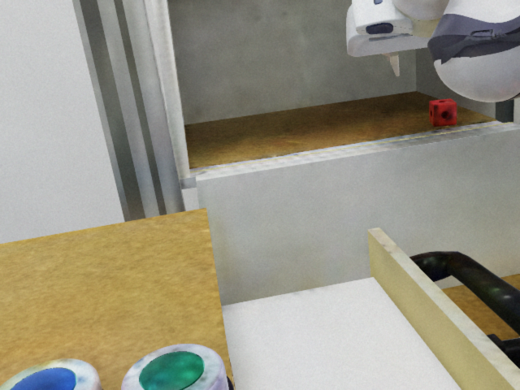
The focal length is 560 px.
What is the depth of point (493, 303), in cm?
56.7
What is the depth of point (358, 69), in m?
1.093
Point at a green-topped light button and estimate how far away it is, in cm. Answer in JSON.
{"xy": [223, 382], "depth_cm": 34.9}
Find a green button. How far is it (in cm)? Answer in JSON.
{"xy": [171, 373], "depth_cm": 34.9}
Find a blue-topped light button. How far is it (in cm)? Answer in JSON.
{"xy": [85, 378], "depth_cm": 35.6}
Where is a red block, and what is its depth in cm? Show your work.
Location: (444, 116)
Edges: (429, 112), (456, 112)
Span in the image = 456 − 429 = 27 px
Real span ≈ 4.2 cm
Depth = focal length × real span / span in the image = 560 × 4.2 / 27 = 87.1 cm
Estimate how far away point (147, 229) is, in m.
0.673
